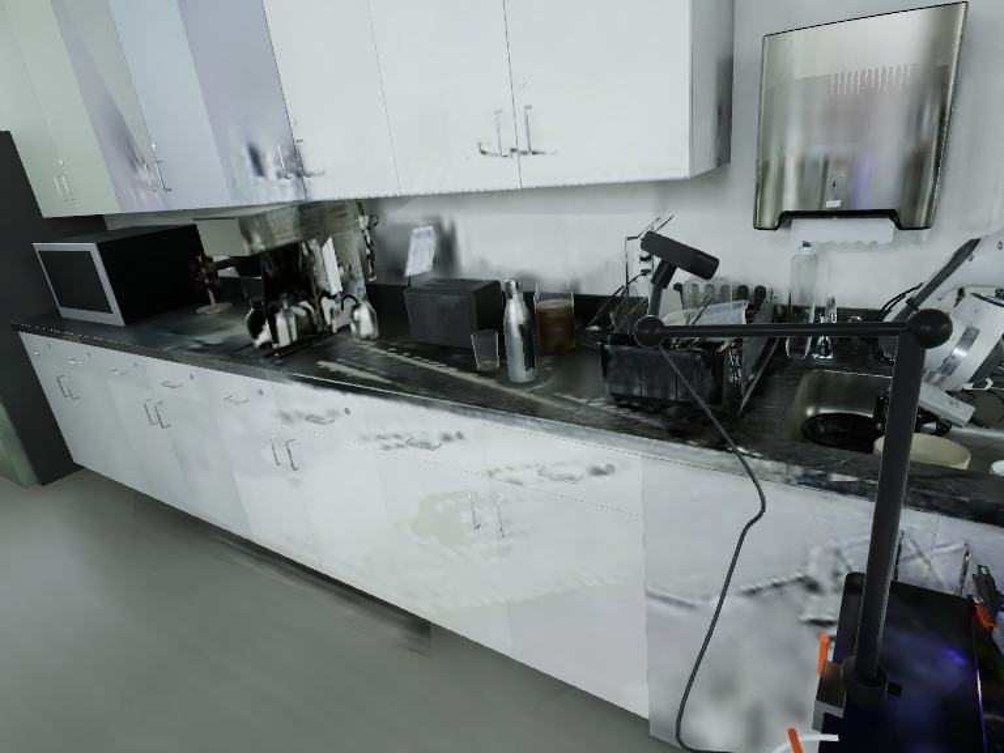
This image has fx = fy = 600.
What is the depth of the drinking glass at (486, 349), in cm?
169.8
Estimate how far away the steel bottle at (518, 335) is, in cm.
150.0
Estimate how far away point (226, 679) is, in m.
1.844
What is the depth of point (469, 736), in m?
1.576
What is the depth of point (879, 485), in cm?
65.6
